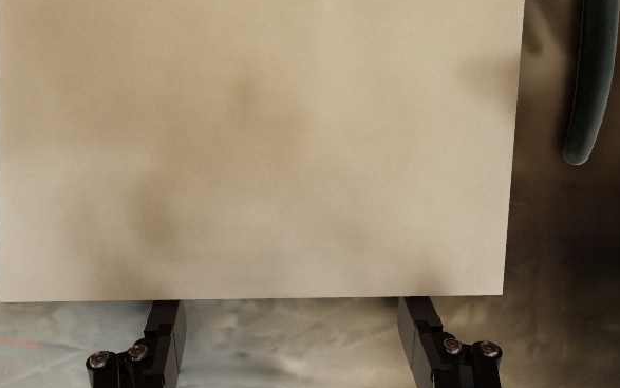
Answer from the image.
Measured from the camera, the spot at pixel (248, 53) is 15.6 cm away.
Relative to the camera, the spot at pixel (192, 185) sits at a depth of 16.0 cm.
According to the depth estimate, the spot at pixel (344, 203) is 16.5 cm from the camera.
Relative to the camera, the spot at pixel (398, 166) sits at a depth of 16.5 cm.
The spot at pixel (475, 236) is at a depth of 17.0 cm.
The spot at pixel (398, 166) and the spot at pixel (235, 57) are 5.9 cm apart.
